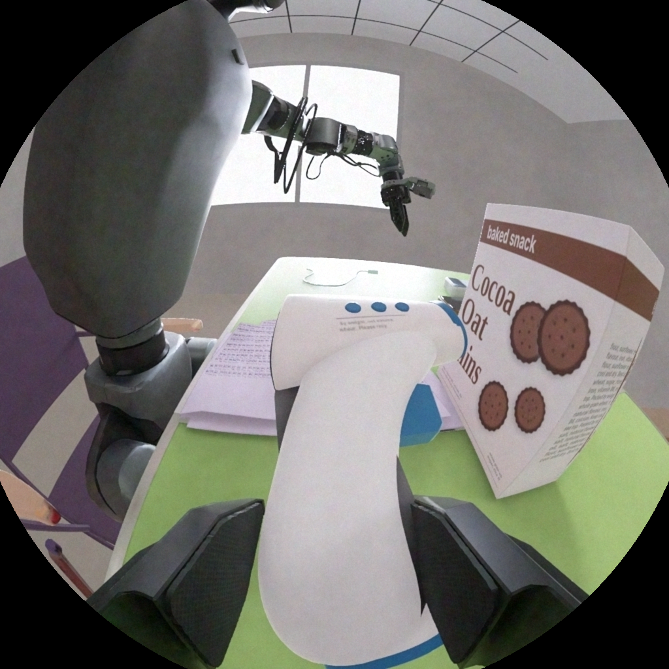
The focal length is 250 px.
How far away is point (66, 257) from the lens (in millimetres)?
86

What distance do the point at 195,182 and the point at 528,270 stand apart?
25.3 centimetres

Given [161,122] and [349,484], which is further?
[161,122]

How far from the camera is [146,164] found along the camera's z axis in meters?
0.10

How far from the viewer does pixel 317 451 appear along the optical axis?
61 mm

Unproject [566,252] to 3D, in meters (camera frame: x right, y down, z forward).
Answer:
(0.124, -0.044, 0.089)

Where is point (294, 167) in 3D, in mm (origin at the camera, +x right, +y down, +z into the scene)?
(-58, -243, 308)

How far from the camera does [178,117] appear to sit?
3.69 inches

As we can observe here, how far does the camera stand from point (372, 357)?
8.6cm

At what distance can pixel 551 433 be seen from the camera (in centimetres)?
9.0

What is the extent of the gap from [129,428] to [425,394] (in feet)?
0.96

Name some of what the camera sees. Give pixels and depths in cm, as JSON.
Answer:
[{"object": "white box", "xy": [543, 387], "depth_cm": 10.3}]

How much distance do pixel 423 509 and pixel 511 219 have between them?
0.606ft

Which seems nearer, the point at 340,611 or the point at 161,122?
the point at 340,611

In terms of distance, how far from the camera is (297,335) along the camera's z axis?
0.09 m

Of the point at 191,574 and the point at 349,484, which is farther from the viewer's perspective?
the point at 349,484

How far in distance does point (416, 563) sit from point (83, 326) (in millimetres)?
252

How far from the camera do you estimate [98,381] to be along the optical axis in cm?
17.7
